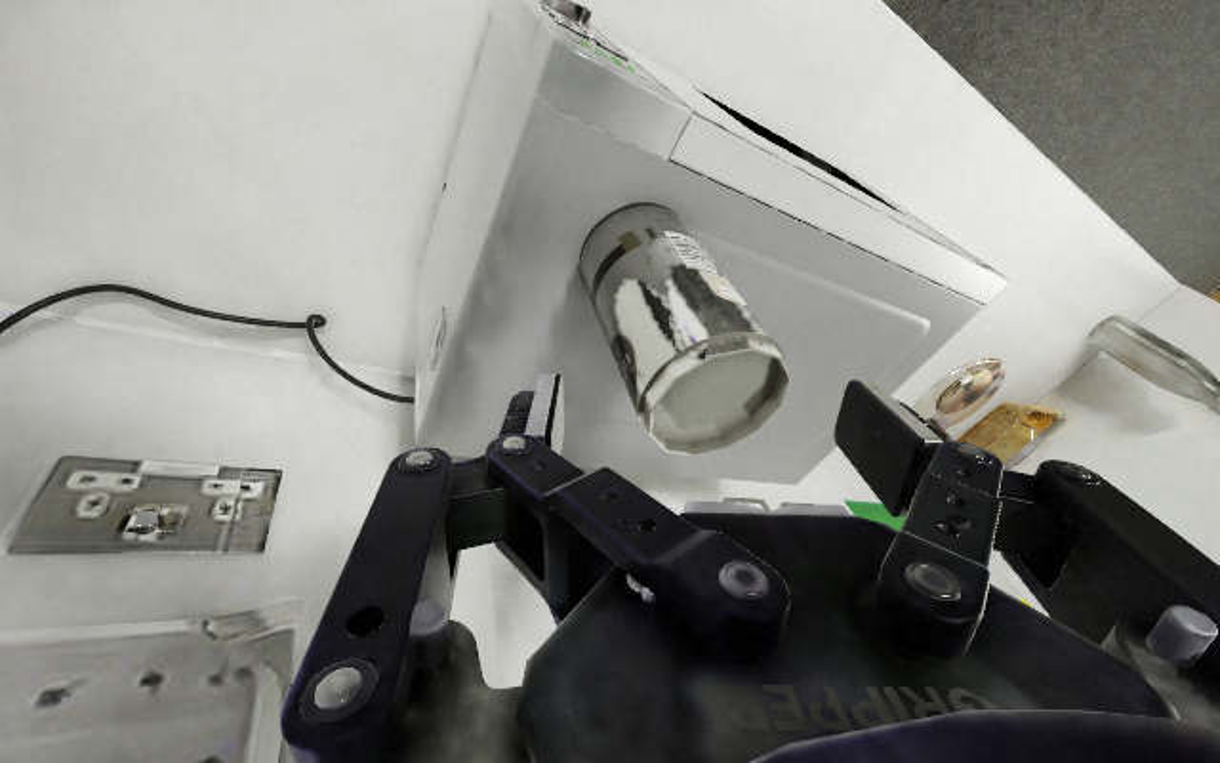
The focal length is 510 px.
Prompt: how long is the thing, the cylindrical container
Report lengths in inches. Number only.
Response: 5.7

Prompt: In the real world, how wide is the cylindrical container (inches)? Number only.
Response: 2.7

Prompt: please estimate depth for the golden-brown block near (1009, 418)
Report lengths in inches. Number only.
Response: 44.1

